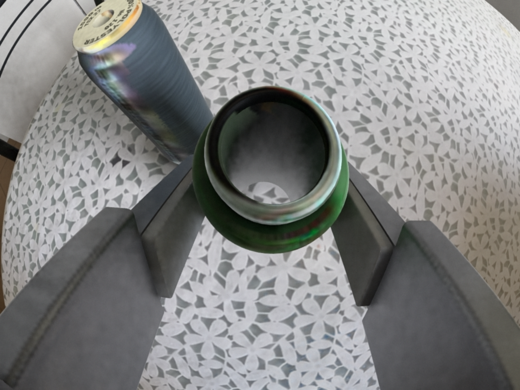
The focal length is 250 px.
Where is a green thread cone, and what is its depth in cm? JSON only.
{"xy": [228, 146], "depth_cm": 5.4}
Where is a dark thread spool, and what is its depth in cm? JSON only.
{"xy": [122, 59], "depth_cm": 6.5}
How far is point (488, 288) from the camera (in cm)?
2.3
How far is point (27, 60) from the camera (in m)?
0.544
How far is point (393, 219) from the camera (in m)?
0.050
